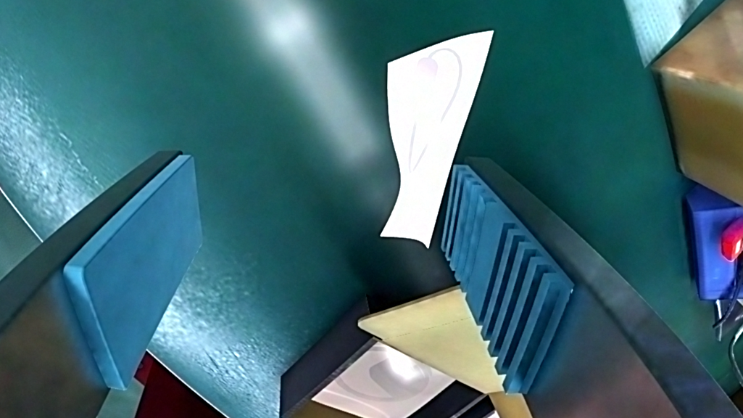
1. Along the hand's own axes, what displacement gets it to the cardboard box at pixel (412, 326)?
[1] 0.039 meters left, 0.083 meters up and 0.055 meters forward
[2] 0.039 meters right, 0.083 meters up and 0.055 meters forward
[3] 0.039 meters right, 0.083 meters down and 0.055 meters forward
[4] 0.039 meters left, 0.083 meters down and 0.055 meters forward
[3]
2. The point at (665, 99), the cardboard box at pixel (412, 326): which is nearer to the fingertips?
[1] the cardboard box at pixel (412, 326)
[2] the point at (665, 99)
[1]
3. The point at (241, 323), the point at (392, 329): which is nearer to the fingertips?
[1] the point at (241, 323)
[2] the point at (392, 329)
[2]
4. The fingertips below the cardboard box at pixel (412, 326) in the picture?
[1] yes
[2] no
[2]
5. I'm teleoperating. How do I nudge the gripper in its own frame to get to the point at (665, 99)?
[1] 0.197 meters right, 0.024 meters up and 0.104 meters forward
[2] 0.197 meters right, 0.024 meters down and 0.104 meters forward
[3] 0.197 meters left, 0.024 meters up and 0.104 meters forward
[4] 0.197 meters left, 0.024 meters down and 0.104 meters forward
[1]
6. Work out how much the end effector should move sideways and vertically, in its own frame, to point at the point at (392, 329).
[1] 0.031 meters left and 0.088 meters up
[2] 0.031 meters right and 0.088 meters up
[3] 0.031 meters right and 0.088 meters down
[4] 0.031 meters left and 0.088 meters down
[3]
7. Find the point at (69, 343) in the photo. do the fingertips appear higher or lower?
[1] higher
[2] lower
[1]
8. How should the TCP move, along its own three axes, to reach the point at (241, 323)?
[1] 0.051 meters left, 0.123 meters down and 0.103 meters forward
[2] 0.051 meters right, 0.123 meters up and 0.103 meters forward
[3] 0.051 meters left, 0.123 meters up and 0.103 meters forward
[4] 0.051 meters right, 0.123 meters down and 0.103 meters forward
[1]
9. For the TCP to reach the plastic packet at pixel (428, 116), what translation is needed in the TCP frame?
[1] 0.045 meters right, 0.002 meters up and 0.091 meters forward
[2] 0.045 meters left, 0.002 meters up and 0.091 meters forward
[1]
